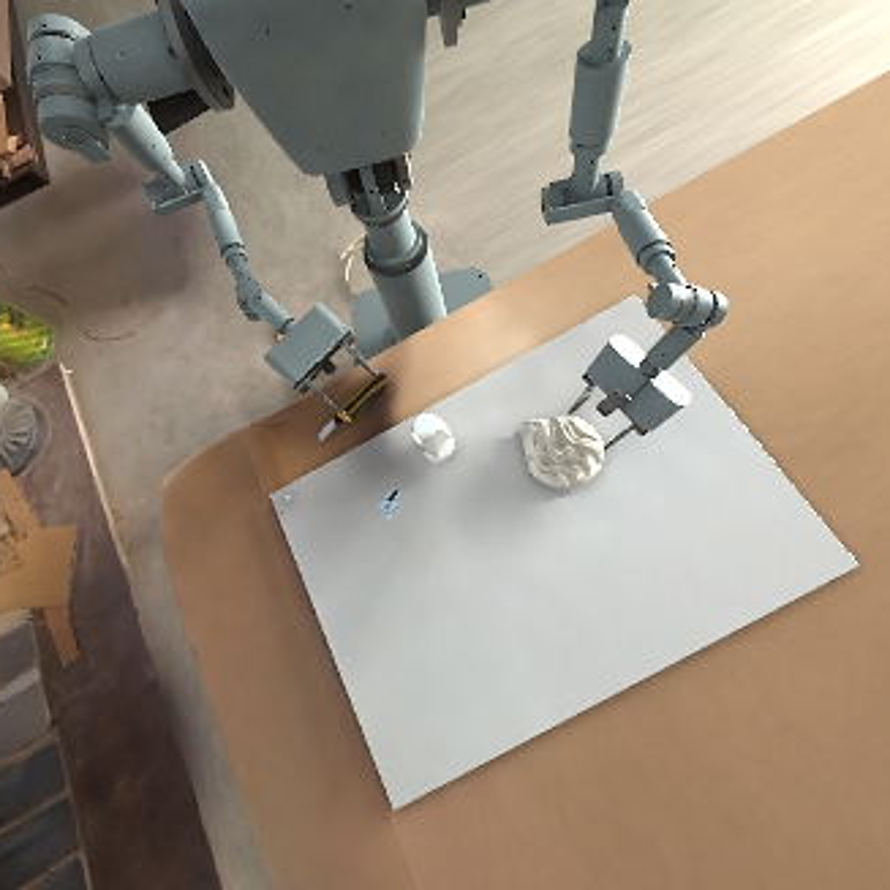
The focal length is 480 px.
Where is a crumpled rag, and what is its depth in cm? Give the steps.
Position in the image: (570, 455)
Edge pixels: (525, 451), (603, 451)
Span in pixels = 603 - 525 = 78 px
Actual span ~ 14.4 cm
Distance = focal length * actual span / span in pixels = 480 * 14.4 / 78 = 88.6 cm
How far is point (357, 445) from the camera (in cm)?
106.5
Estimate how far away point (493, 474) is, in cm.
97.1
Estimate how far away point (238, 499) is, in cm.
108.7
